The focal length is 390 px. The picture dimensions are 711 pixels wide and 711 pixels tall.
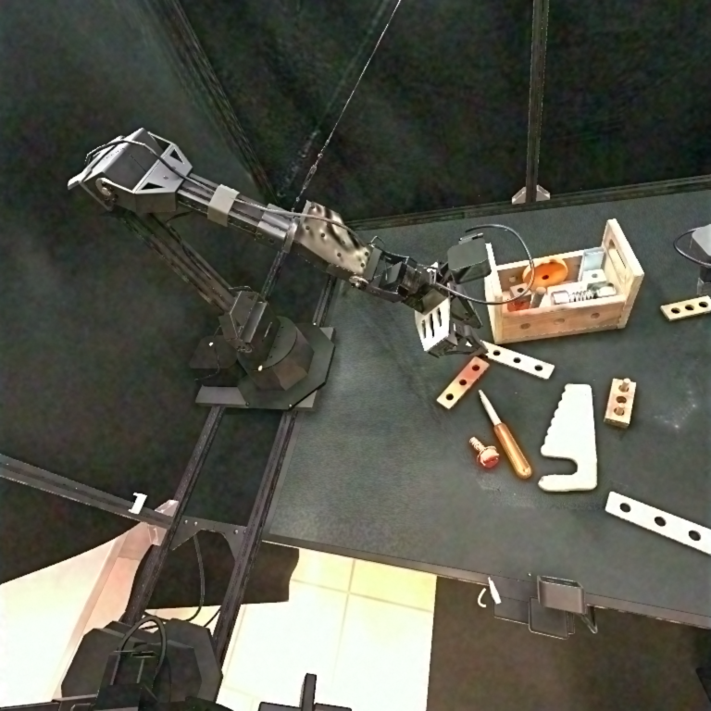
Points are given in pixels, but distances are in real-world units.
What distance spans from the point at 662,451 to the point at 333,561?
3.505 ft

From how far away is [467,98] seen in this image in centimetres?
73.3

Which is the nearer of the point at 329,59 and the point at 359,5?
the point at 359,5

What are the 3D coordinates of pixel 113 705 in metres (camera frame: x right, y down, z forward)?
(-0.202, 0.292, 0.328)

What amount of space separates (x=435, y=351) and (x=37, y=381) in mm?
517

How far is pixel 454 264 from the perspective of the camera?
48.8 centimetres

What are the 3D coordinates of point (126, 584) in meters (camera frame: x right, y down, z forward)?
(-0.863, 0.863, 1.482)

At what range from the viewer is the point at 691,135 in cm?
71.2

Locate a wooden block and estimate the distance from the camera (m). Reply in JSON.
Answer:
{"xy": [617, 393], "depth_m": 0.583}

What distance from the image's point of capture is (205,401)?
0.802 metres

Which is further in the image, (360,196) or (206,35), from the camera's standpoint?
(360,196)

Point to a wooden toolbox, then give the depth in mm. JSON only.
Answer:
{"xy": [568, 319], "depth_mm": 645}

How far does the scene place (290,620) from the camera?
4.097 feet

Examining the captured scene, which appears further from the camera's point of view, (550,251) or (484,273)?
(550,251)

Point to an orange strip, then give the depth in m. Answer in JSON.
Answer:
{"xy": [453, 390], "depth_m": 0.678}

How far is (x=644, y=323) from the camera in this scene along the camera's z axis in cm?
64.9

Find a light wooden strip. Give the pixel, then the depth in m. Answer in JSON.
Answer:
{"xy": [504, 357], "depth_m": 0.684}

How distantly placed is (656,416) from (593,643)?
0.810 m

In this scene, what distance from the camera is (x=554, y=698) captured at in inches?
38.45

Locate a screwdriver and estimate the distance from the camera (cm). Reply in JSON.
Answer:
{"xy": [509, 442], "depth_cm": 58.7}

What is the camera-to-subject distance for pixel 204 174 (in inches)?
30.77

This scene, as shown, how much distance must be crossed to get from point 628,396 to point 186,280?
675 mm
